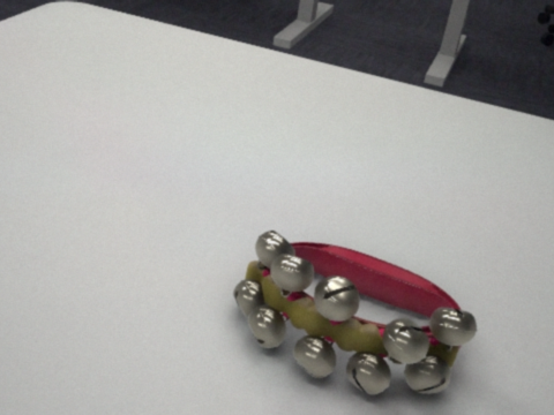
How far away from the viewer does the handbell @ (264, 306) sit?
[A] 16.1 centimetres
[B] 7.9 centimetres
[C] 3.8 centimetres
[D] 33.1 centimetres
[D]
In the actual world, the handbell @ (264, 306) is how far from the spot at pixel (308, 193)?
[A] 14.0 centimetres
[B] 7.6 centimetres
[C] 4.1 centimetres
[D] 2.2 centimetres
[A]
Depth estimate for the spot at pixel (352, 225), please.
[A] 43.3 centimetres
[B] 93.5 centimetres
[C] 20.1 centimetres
[A]
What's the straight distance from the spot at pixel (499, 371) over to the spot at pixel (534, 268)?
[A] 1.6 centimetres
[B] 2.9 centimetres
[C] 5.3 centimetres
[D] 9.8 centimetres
[D]
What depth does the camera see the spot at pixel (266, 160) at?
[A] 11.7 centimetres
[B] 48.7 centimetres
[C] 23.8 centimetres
[B]
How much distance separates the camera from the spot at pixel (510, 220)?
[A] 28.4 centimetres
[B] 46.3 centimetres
[B]
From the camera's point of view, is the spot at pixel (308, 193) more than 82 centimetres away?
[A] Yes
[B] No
[B]
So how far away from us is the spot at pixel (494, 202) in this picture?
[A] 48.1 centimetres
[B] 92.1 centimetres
[A]
